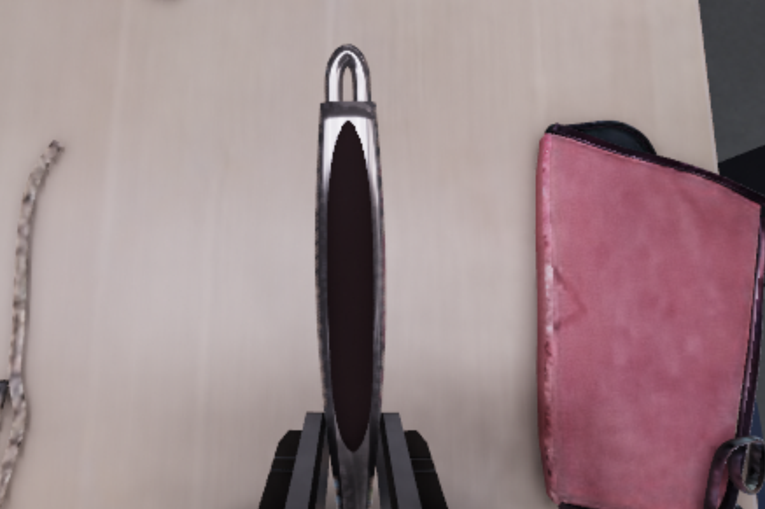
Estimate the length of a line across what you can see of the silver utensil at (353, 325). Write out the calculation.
True size ≈ 1.8 cm
Edges: (316, 325), (385, 325)
Size in pixels = 385 - 316 = 69 px
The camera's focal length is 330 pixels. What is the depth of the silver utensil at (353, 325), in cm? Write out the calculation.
Distance = focal length × true size / size in pixels = 330 × 1.8 / 69 = 8.6 cm
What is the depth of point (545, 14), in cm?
30.3
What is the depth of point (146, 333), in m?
0.268
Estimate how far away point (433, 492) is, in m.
0.080
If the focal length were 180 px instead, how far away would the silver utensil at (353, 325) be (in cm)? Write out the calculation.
Distance = focal length × true size / size in pixels = 180 × 1.8 / 69 = 4.7 cm
